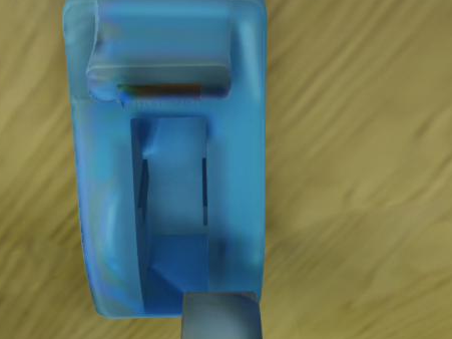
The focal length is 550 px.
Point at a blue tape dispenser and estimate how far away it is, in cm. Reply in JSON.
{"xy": [184, 113], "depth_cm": 14.8}
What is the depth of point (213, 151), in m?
0.151
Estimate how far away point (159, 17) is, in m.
0.134
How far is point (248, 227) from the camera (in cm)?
15.6
